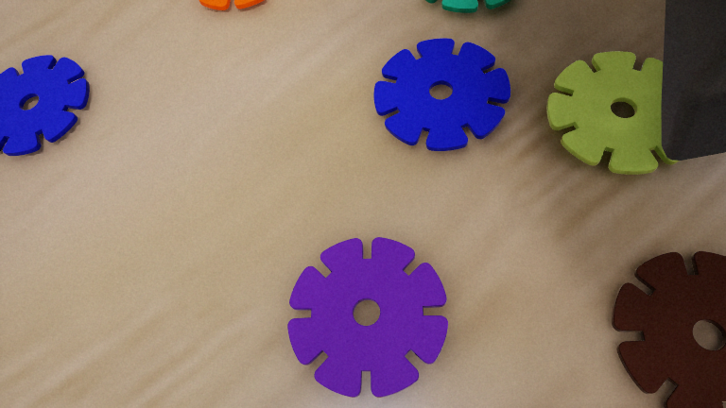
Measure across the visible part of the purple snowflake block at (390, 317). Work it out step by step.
True size ≈ 2.9 cm
Opposite edges: (304, 317), (445, 317)
Size in the image = 445 - 304 = 141 px
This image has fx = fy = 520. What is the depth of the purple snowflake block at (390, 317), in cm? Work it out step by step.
Distance = focal length * true size / size in the image = 520 * 2.9 / 141 = 10.7 cm
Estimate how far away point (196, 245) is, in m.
0.120
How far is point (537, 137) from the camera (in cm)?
12.1
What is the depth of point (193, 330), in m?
0.112
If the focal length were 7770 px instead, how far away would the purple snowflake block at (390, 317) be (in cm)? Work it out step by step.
Distance = focal length * true size / size in the image = 7770 * 2.9 / 141 = 159.8 cm
